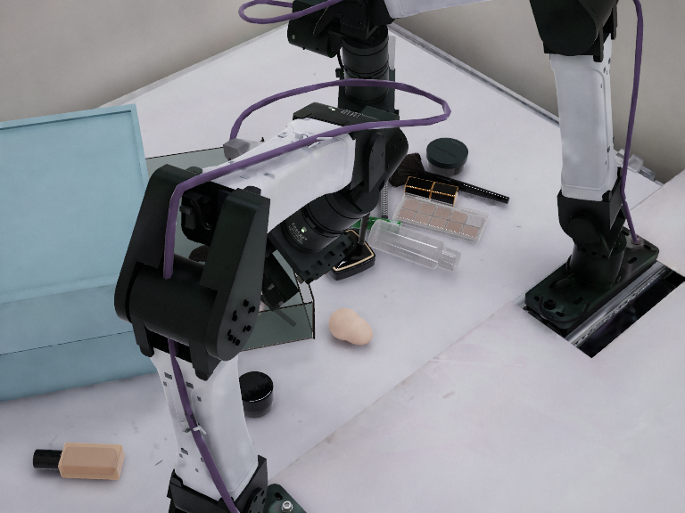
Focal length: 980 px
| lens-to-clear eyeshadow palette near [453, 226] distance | 1.356 m |
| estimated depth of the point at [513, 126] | 1.539 m |
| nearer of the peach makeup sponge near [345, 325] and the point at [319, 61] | the peach makeup sponge near [345, 325] |
